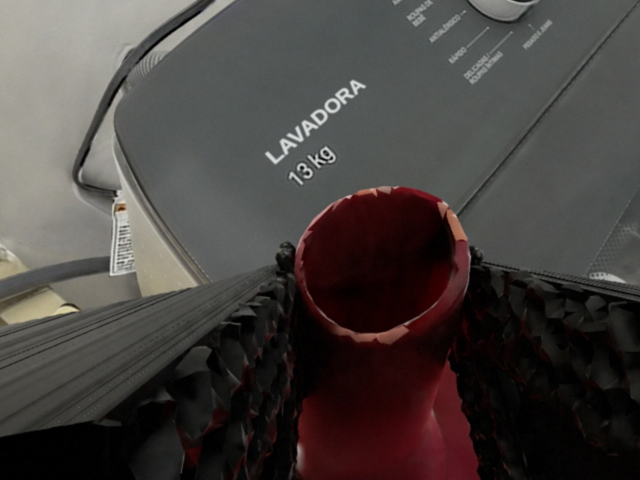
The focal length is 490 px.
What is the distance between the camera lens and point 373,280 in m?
0.093

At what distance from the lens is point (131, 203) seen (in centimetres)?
27.6

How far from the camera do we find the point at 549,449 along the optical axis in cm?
6.0

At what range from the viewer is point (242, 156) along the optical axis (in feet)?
0.869

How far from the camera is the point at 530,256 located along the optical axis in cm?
28.2

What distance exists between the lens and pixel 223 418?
0.99 inches

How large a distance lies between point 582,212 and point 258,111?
0.668ft

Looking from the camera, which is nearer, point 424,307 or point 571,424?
point 571,424

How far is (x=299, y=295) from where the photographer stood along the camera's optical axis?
6.4 centimetres

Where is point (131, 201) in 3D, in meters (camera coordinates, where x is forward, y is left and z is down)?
(0.271, 0.103, -0.021)

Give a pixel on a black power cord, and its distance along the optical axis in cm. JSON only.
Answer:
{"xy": [90, 137], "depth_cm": 37.6}

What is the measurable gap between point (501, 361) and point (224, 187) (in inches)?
8.35

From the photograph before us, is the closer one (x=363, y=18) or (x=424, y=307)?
(x=424, y=307)

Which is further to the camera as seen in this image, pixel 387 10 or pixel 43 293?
pixel 43 293

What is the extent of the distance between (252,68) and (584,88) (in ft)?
0.792

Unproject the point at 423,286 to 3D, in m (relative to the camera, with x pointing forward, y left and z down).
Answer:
(0.087, -0.018, 0.008)

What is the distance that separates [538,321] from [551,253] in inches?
10.07

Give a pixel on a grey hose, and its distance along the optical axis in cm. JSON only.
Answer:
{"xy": [56, 272], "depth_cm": 38.8}

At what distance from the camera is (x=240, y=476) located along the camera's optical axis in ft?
0.103
